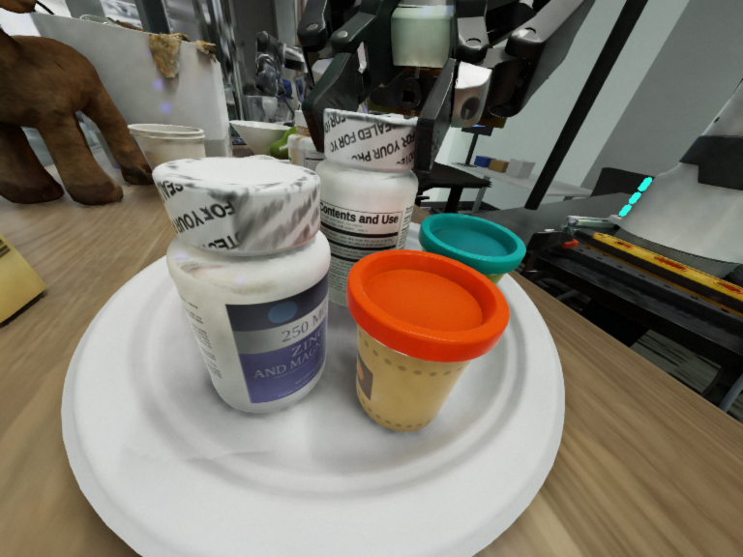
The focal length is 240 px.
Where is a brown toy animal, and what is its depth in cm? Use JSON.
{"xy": [54, 85], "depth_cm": 18.7}
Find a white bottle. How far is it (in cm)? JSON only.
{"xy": [274, 324], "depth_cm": 6.7}
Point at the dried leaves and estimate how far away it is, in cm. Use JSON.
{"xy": [160, 43], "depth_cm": 26.0}
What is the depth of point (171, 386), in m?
0.085
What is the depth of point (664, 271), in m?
0.322
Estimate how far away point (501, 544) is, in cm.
7.2
